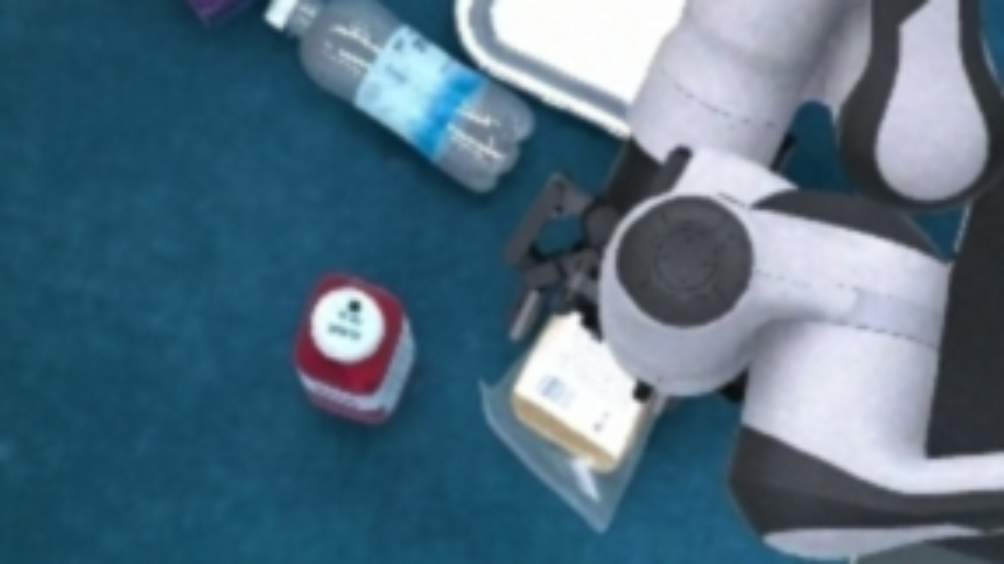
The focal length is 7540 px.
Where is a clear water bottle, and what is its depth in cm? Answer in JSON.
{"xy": [341, 57], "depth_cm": 442.1}
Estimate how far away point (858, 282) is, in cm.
387.3
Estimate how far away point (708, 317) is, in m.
3.838
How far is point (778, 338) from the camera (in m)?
3.884
